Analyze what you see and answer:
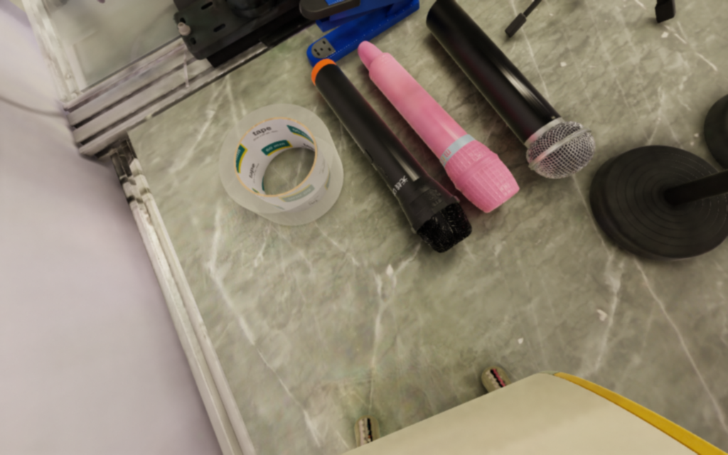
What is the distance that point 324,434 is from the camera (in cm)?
23.3

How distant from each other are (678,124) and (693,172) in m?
0.07

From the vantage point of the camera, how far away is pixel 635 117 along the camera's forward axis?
26.4cm

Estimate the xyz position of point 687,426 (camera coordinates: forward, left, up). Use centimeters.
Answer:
(20.8, -26.6, -16.4)

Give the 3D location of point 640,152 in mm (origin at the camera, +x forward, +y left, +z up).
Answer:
(240, -262, 71)

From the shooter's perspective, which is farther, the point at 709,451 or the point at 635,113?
the point at 635,113

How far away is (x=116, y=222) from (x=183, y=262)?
0.12 metres

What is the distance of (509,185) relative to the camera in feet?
0.72

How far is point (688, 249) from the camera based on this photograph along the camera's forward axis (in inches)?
8.64

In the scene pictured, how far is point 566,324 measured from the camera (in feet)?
0.76

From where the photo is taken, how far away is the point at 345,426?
0.762 ft

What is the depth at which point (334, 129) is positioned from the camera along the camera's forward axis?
295 mm

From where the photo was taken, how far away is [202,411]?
0.927ft

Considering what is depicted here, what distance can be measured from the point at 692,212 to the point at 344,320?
1.074 feet

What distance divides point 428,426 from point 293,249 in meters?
0.19
